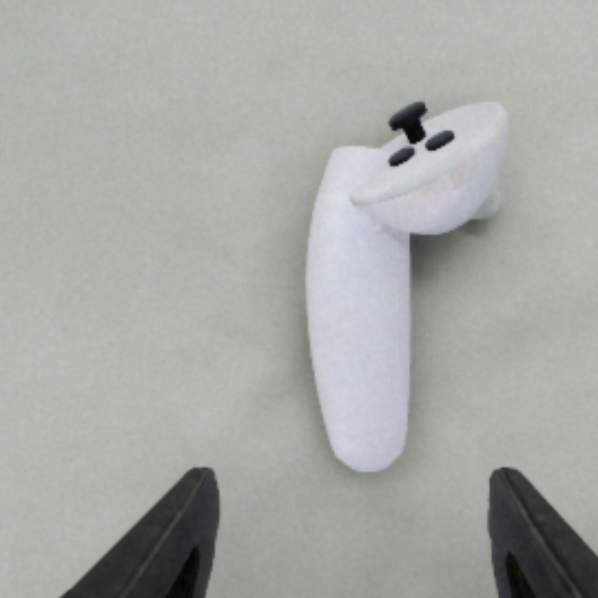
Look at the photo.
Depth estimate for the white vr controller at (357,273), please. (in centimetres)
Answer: around 13.8 centimetres
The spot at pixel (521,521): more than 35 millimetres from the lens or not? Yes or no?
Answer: yes
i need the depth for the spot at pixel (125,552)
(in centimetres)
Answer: around 7.4 centimetres
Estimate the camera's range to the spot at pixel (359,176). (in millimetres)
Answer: around 140 millimetres
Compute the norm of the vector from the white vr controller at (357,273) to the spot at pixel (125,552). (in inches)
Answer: around 3.6 inches
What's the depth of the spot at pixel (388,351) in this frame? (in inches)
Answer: around 5.5 inches
